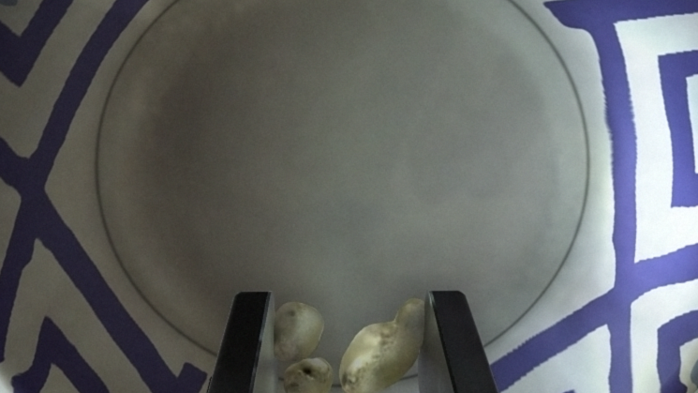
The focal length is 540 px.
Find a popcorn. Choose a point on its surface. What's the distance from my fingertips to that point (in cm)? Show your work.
Where the fingertips would meet: at (350, 331), depth ≈ 9.9 cm
Popcorn: at (392, 349), depth ≈ 9.2 cm
Forward = object depth - fingertip depth = 9.2 - 9.9 = -0.7 cm
Right of the fingertips ≈ 0.7 cm
Down from the fingertips ≈ 0.2 cm
Distance = sqrt(forward^2 + right^2 + down^2) = sqrt((-0.7)^2 + 0.7^2 + 0.2^2) = 1.0 cm
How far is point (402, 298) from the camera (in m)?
0.119
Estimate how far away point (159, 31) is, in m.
0.085
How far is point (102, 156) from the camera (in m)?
0.096
